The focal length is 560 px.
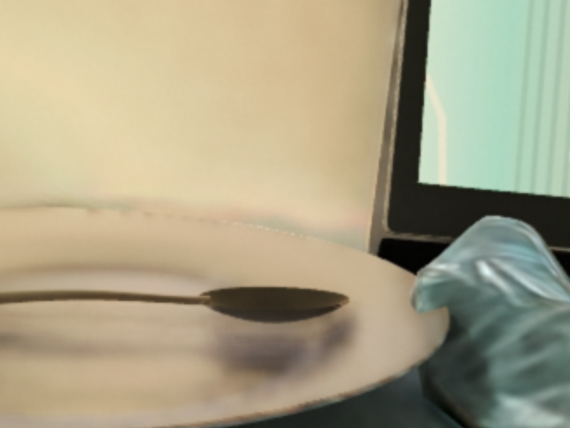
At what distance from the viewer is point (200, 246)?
0.268 m

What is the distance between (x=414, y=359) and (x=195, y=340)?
0.080 meters

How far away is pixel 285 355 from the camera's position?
0.561 ft

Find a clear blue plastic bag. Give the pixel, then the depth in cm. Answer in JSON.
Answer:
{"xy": [499, 381], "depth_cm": 14.4}

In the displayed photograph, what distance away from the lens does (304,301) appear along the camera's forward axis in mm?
201

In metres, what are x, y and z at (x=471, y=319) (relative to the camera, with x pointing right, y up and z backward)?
(0.057, -0.032, -0.163)

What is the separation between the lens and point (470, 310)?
0.166 metres

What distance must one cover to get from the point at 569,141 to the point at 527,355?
174 mm

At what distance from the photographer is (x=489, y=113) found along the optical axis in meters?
0.284

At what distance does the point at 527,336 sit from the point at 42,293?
14.7 centimetres

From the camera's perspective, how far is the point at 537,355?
14.6 centimetres

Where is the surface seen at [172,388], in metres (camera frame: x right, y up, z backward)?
(-0.029, -0.046, -0.142)

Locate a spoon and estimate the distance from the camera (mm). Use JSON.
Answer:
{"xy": [233, 298], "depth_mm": 199}

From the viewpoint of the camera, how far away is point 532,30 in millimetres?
288

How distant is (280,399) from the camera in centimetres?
10.3

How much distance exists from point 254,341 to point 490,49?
197 millimetres
